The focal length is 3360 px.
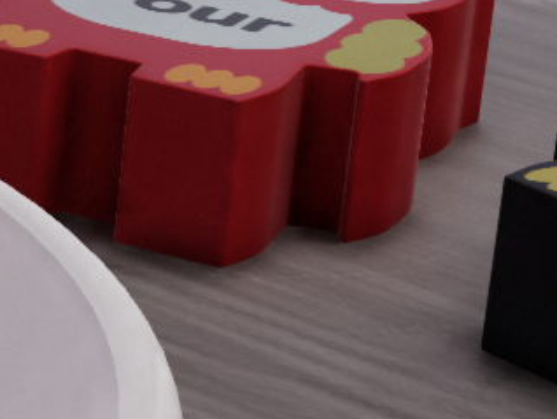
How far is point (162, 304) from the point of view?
33.3 centimetres

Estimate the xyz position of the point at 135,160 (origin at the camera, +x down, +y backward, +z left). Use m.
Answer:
(-0.005, -0.345, 0.015)

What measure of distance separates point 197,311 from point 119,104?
2.8 centimetres

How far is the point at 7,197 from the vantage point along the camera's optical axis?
0.598 feet

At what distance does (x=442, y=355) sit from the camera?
329mm

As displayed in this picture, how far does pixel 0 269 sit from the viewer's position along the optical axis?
0.179 meters

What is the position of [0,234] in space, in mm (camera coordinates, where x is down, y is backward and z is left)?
(1, -180, 15)

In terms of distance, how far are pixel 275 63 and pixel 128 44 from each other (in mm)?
16

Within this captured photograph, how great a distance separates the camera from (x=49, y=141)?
0.351m

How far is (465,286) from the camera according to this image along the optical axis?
0.348 meters

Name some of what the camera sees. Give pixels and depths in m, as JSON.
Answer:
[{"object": "red owl toy", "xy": [121, 88], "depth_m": 0.349}]

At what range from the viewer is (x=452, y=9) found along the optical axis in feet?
1.255

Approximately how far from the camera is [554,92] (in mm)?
419
